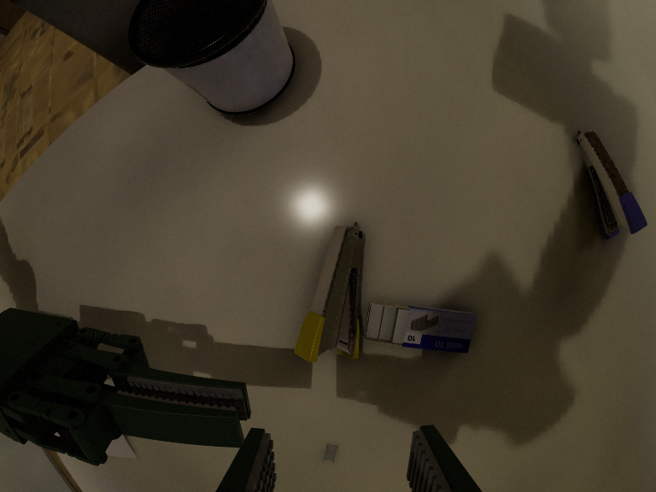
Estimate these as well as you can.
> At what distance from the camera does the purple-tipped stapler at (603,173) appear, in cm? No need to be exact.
18
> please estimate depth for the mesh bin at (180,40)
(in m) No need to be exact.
0.18
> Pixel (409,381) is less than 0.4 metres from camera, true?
Yes.
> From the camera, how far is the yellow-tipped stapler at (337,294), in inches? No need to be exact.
8
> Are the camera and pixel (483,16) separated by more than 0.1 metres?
Yes.
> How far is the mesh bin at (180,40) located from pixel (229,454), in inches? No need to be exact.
14
